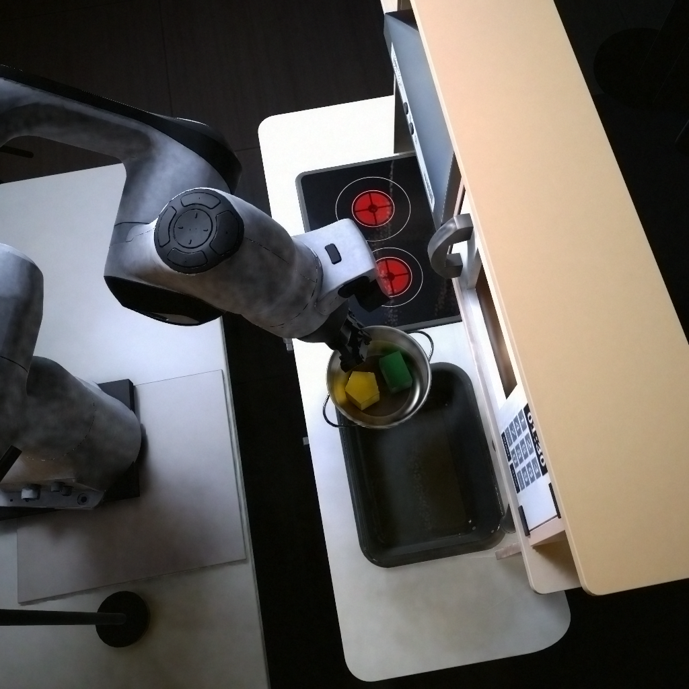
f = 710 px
sensor-to-yellow block located at (367, 393) distance (centimeters) ... 82.1
camera-to-surface at (233, 494) distance (centimeters) ... 99.3
the surface at (44, 27) camera distance (centimeters) ... 190.7
depth to the surface at (605, 210) (centimeters) ... 54.9
distance camera to the green block located at (397, 369) (centimeters) ... 83.2
which farther the surface at (396, 201) vs the surface at (632, 22) ... surface at (632, 22)
the surface at (375, 151) depth (from camera) (centimeters) ... 105.7
the surface at (544, 560) depth (centimeters) ... 58.5
